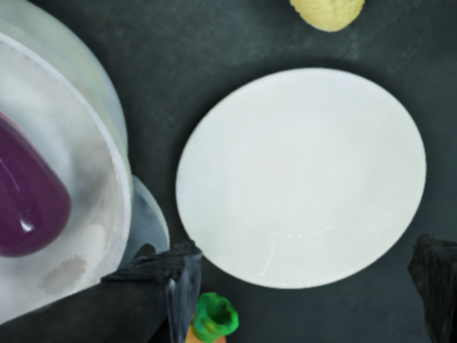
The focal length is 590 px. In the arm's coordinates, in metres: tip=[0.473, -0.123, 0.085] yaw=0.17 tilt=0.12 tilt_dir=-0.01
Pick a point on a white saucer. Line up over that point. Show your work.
White saucer: at (311, 178)
Going straight down, the gripper lands at: (266, 109)
Offset right in the image ~ 0.019 m
Offset up in the image ~ -0.034 m
Image right, in the arm's axes = (cos(yaw), sin(yaw)) = (cos(0.17), sin(0.17)) = (0.986, 0.169)
Image up, in the arm's axes = (-sin(yaw), cos(yaw)) = (-0.169, 0.986)
Move = offset right * image right + offset up * image up = 0.019 * (0.986, 0.169) + (-0.034) * (-0.169, 0.986) = (0.024, -0.030) m
Goal = tip + move = (0.473, -0.123) + (0.024, -0.030) = (0.497, -0.153) m
Length of the move = sqrt(0.024**2 + (-0.030)**2) = 0.038 m
Lined up before moving (within 0.02 m)? 0.038 >= 0.02, so no
